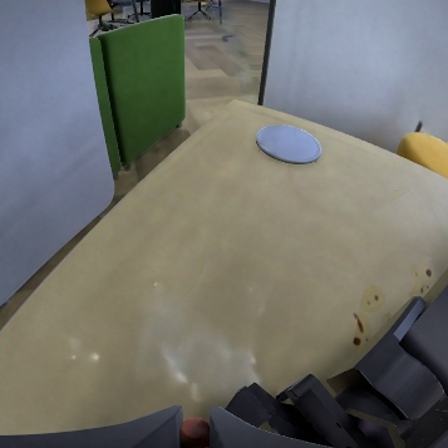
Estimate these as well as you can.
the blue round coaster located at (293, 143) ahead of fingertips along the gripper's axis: 31.5 cm
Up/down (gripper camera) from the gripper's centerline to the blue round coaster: Up
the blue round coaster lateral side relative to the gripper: Right
